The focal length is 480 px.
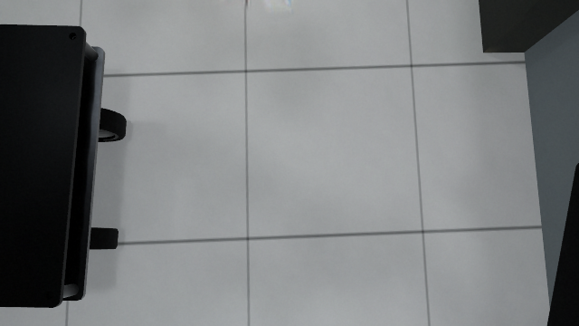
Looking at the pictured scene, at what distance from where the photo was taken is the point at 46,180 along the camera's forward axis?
0.788m

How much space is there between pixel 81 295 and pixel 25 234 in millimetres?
151

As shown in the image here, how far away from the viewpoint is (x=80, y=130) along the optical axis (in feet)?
2.932

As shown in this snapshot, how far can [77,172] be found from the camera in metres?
0.881

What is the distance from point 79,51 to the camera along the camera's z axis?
2.703 ft

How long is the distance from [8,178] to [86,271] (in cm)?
20.5

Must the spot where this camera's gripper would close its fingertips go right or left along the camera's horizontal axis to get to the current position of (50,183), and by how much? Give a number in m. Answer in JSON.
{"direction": "left", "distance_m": 0.387}

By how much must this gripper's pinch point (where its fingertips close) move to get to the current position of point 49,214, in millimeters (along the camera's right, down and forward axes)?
(-385, 70, 720)

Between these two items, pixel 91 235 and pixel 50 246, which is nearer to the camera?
pixel 50 246

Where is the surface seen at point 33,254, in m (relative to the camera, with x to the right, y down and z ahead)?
(-0.408, 0.145, 0.769)

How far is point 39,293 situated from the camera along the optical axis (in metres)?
0.759

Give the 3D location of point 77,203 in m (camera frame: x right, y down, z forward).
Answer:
(-0.383, 0.073, 0.873)

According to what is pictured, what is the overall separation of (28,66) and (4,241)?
0.292 m

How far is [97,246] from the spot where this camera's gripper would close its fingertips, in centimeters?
102.3

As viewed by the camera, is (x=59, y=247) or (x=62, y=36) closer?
(x=59, y=247)

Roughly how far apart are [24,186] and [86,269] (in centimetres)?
18.2

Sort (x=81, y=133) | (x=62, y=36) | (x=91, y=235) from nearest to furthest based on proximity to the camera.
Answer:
(x=62, y=36) → (x=81, y=133) → (x=91, y=235)

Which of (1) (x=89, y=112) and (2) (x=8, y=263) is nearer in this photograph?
(2) (x=8, y=263)

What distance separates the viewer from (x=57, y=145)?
797mm

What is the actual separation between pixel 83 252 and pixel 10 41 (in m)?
0.384

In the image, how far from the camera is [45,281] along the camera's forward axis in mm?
763

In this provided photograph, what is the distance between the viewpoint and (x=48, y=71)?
2.682 feet

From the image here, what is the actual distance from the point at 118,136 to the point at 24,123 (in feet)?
1.007

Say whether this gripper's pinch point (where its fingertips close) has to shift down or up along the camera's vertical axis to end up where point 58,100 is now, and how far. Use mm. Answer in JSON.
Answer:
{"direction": "up", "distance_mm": 118}

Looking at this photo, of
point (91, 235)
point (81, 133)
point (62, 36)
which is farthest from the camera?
point (91, 235)

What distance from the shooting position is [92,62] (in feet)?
3.003

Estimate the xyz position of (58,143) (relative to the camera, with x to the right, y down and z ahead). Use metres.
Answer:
(-0.382, -0.032, 0.798)
